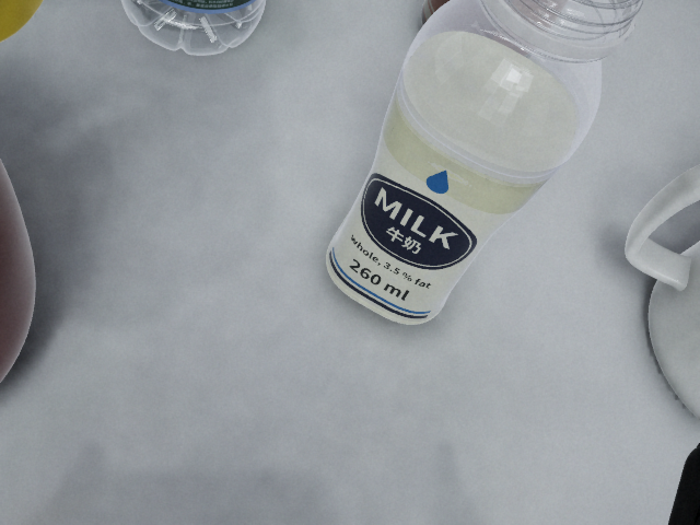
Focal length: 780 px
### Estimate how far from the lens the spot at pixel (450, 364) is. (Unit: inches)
11.3 in

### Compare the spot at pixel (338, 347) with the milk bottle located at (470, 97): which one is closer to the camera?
The milk bottle located at (470, 97)

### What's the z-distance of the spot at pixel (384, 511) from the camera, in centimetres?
25.3 cm

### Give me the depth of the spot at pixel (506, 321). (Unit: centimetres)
30.4 cm

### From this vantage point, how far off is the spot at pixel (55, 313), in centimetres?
25.7 cm

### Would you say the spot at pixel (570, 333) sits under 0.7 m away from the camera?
Yes

